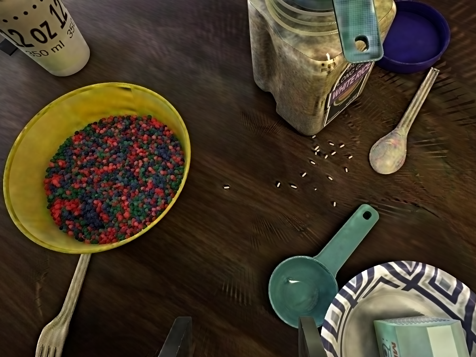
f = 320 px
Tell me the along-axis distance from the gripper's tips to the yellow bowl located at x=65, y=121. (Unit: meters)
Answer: 0.21 m
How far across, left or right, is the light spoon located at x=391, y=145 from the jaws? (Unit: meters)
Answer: Right: 0.15 m
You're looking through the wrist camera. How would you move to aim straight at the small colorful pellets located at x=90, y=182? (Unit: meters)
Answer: Left: 0.16 m; up: 0.05 m
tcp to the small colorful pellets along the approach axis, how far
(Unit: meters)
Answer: 0.19 m
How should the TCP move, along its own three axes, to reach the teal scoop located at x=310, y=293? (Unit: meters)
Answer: Right: 0.06 m; down: 0.06 m; forward: 0.16 m
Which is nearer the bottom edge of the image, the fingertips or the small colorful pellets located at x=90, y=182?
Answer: The fingertips
